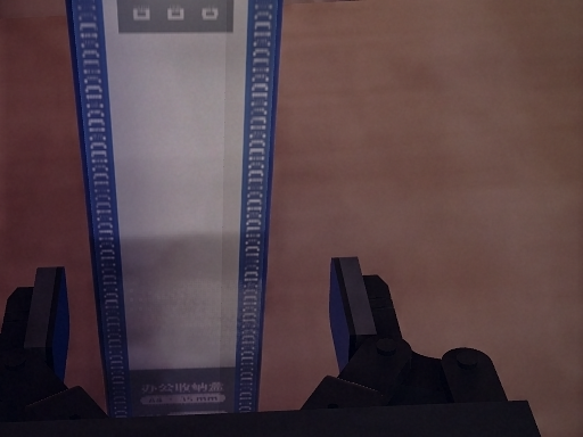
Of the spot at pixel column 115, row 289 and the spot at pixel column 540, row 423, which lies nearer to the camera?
The spot at pixel column 115, row 289.

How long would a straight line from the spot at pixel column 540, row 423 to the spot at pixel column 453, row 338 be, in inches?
Approximately 2.0 in.

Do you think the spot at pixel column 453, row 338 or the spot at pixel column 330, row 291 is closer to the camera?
The spot at pixel column 330, row 291.

